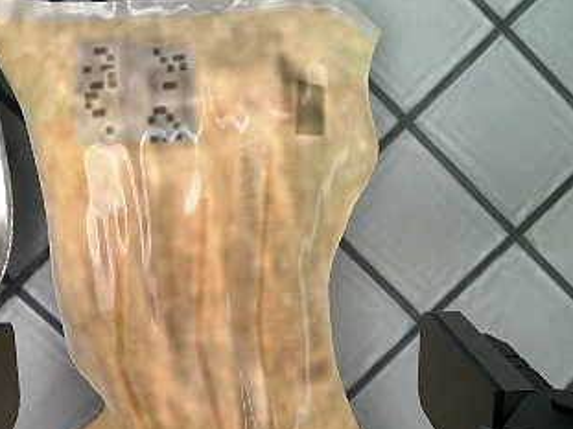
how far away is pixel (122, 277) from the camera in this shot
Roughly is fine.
17 cm.

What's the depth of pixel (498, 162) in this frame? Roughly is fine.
21 cm.

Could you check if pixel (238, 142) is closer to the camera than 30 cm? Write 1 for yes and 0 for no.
1

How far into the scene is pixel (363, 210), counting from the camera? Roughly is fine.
20 cm.

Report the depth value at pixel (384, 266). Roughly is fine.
21 cm.

